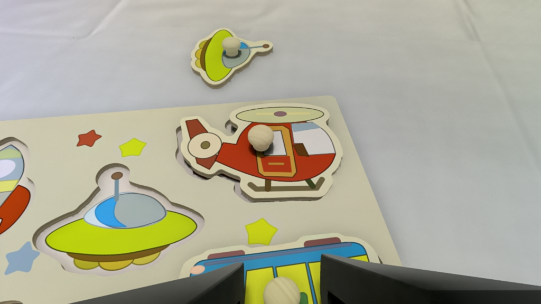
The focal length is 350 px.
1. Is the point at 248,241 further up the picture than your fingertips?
yep
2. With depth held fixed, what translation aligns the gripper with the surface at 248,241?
13 millimeters left / 3 millimeters up
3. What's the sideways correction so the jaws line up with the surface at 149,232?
55 millimeters left
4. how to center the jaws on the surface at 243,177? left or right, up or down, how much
16 millimeters left / 25 millimeters up
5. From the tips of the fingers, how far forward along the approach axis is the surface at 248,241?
23 millimeters
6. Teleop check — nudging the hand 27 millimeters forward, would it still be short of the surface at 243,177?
yep
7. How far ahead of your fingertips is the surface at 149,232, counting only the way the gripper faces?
29 millimeters
